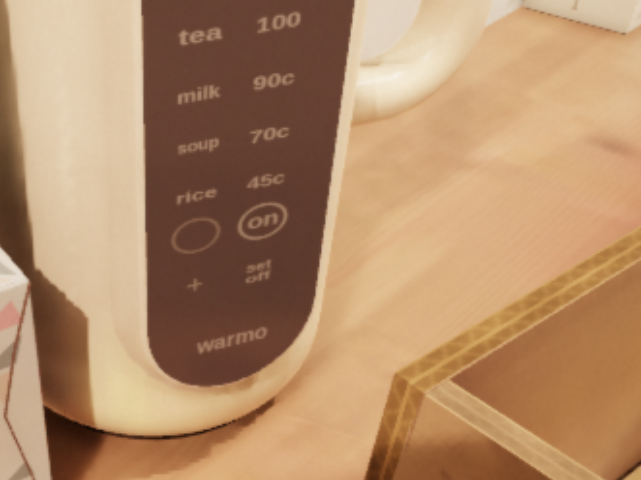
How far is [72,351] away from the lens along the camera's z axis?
12.52 inches

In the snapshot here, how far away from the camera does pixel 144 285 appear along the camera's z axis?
28.3 centimetres

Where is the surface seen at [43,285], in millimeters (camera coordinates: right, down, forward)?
(-101, 16, 305)

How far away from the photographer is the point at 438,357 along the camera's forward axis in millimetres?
160

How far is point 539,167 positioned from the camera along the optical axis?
1.934ft

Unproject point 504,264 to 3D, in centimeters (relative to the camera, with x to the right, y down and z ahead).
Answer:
(9.1, 1.6, 49.9)

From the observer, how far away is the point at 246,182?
28.3 cm

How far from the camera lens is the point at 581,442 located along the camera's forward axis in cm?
23.9

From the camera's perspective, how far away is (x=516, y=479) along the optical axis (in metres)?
0.14

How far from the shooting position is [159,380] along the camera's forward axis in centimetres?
32.4

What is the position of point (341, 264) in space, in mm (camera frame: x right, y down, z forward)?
(8, 15, 483)

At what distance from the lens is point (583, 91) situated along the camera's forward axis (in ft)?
2.24
